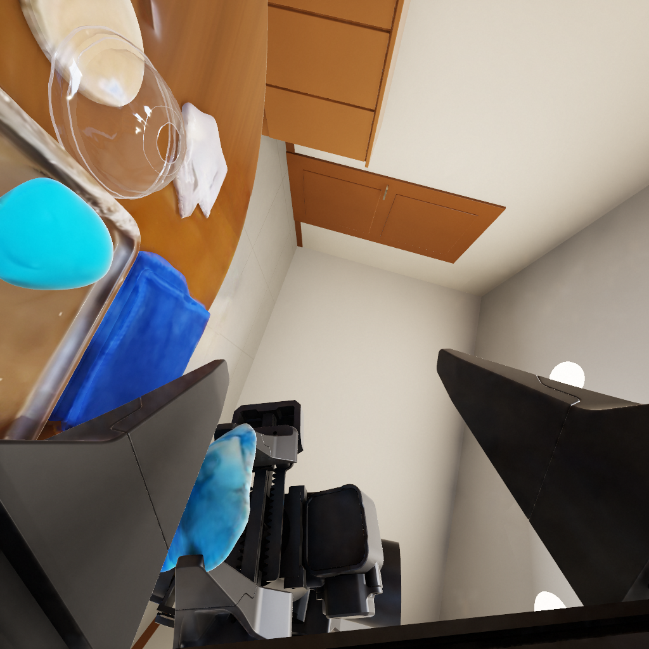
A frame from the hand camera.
| the blue dough ball @ (59, 250) range from camera | 12.8 centimeters |
| more distant: point (270, 408) or point (154, 540) | Point (270, 408) |
| point (561, 422) vs point (264, 544) farther | Point (264, 544) |
| est. distance point (565, 407) to the blue dough ball @ (59, 250) | 20.1 centimeters |
| nearer to lens (point (565, 407) / point (47, 383)) | Point (565, 407) |
| point (624, 401) range from camera | 6.1 centimeters |
